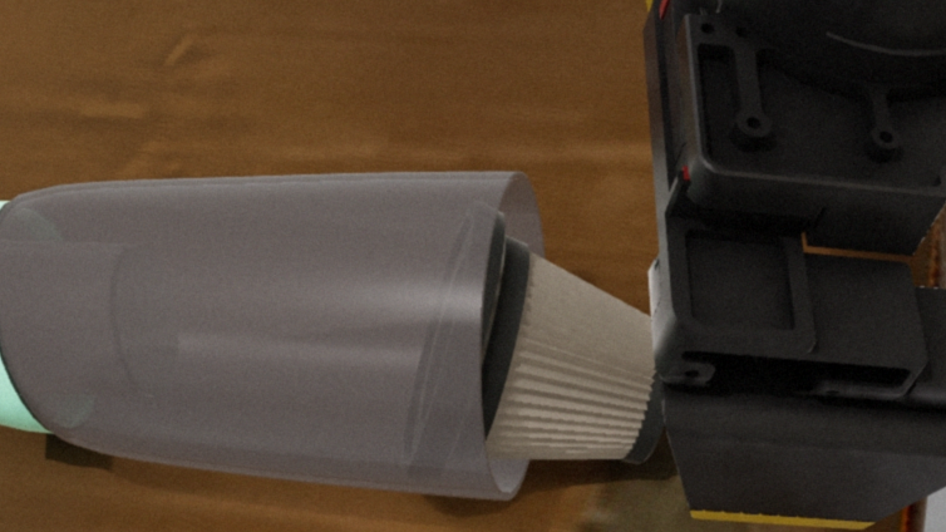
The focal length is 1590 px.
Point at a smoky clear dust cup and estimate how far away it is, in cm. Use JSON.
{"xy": [126, 286], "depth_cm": 37.7}
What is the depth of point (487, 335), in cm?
37.0
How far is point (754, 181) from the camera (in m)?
0.252
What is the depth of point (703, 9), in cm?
28.0
